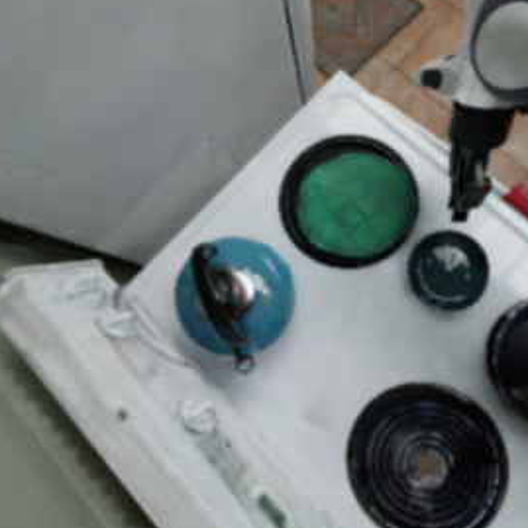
Prompt: How much is the width of the green cloth? (in cm) Use a full sentence.
Response: To fit around the green cloth, the fingers should spread 20.2 centimetres.

Prompt: Work out which of the stove knob at pixel (116, 318) and the green cloth is closer to the camera. Use a full sentence.
Response: Checking the stove knob at pixel (116, 318) against the green cloth, the one with less depth is the stove knob.

Prompt: How wide must the gripper open to fit around the blue kettle at pixel (271, 287)? (in cm) Use a full sentence.
Response: The width of the blue kettle at pixel (271, 287) is 19.2 centimetres.

